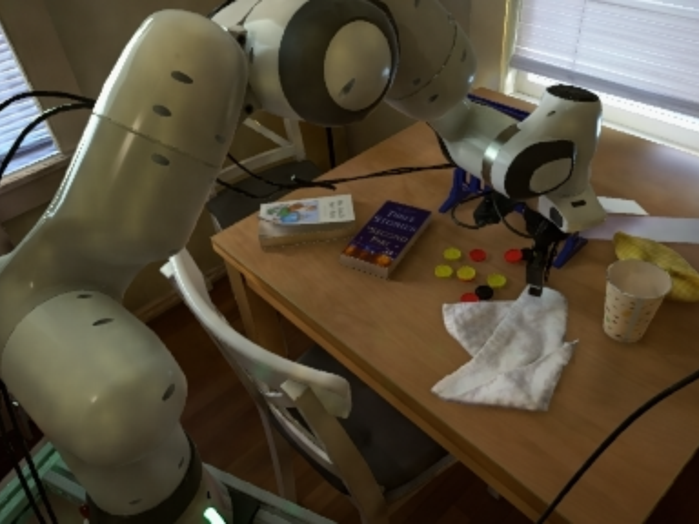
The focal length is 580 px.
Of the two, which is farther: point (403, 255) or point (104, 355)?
point (403, 255)

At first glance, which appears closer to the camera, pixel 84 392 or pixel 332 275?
pixel 84 392

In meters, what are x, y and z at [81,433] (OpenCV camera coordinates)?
(-0.188, 0.121, 0.401)

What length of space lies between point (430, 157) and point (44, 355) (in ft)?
3.56

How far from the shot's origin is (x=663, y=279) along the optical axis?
87.3 centimetres

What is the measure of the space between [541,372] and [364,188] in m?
0.59

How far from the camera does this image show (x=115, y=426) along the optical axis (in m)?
0.41

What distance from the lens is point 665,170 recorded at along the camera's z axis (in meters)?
1.25

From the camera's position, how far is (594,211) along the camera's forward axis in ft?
2.69

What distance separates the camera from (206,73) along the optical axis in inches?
17.22

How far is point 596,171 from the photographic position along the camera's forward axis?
1270 millimetres

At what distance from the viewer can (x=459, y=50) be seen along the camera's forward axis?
1.920ft

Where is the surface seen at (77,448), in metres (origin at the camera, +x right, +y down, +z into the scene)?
(-0.194, 0.133, 0.406)

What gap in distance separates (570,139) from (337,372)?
696 mm

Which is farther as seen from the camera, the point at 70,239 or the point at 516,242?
the point at 516,242

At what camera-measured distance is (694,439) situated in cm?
78.4

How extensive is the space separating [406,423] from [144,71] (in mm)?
884

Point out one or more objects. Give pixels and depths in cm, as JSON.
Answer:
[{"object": "white speckled paper cup", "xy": [627, 279], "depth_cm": 91.5}, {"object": "white book", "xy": [339, 221], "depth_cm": 114.1}, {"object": "purple book", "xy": [392, 222], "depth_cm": 115.0}, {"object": "white cloth", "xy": [514, 344], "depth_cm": 92.1}]
